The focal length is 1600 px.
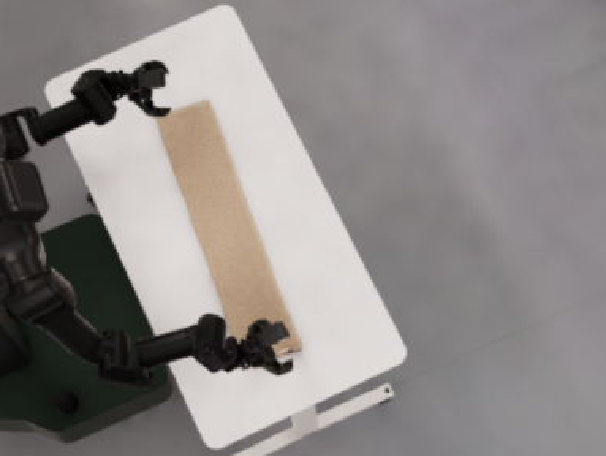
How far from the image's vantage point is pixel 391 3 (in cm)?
555.5

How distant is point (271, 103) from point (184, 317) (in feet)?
2.209

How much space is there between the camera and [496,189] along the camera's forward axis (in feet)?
17.472

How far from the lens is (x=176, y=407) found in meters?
5.117

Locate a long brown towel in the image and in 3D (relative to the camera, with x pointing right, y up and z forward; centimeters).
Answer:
(227, 220), at (-21.2, 2.0, 447.2)

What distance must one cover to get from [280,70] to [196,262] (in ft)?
4.057

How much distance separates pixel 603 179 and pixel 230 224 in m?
1.484

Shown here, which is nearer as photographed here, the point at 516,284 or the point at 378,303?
the point at 378,303

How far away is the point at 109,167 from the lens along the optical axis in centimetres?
454.5

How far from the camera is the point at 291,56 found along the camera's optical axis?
18.052 feet

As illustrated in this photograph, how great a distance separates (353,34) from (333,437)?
4.620 feet

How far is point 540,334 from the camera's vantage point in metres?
5.161

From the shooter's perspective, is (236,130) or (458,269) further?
(458,269)

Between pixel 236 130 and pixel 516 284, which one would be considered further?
pixel 516 284

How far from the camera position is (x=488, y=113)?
5.414 m

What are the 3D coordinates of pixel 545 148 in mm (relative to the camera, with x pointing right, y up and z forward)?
(811, 268, 5368)

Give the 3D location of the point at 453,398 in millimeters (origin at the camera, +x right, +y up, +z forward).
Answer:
(479, -542, 5102)

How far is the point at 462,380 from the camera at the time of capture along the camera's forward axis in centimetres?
511.9
